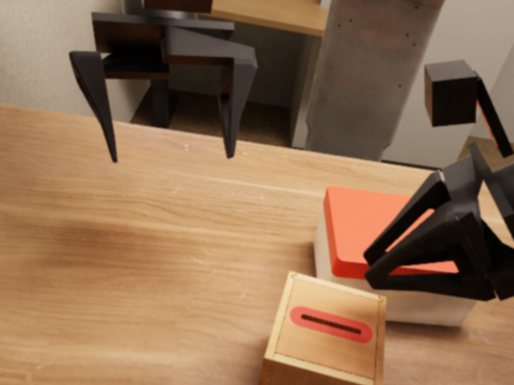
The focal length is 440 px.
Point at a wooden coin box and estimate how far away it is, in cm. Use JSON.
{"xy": [319, 367], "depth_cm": 30.0}
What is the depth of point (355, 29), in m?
0.779
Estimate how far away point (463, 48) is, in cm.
200.4
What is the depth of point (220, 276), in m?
0.459
